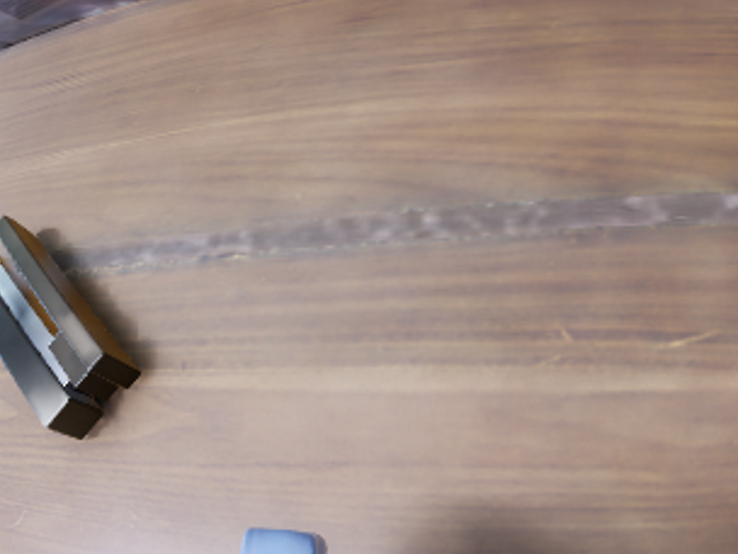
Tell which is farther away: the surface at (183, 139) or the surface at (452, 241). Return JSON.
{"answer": "surface at (183, 139)"}

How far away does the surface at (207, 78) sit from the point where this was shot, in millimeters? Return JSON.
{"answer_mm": 420}

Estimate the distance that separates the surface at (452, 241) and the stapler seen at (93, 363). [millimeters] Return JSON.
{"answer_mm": 188}

